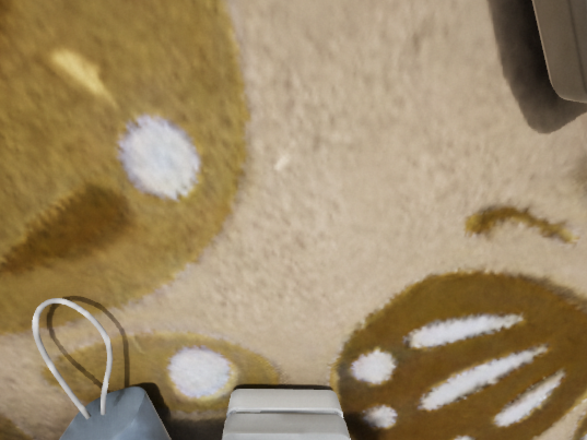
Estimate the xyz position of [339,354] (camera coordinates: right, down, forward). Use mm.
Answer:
(19, 60, 103)

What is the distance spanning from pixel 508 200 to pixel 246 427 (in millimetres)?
124

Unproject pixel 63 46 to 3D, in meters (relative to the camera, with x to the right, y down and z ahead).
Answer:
(-0.063, -0.045, 0.072)

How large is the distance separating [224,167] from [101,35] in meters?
0.045

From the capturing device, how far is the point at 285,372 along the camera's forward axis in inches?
4.20

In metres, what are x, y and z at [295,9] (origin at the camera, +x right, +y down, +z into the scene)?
(-0.001, -0.052, 0.076)

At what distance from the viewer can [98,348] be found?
0.282 feet

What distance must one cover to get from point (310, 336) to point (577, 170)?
105 mm

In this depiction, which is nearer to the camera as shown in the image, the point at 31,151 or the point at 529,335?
the point at 31,151

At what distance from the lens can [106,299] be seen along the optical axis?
85mm

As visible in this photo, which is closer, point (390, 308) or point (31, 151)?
point (31, 151)

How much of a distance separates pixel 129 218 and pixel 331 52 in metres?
0.079

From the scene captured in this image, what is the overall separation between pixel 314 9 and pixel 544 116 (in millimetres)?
73

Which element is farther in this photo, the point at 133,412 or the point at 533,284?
the point at 533,284

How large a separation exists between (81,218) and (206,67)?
61 millimetres

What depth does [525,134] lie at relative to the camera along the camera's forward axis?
8.7cm

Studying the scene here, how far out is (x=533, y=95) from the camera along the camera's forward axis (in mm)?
86

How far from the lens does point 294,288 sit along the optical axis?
0.092 metres

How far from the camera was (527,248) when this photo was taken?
0.327 ft

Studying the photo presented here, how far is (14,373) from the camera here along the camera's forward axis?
0.081m

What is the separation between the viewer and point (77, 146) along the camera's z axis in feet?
0.249
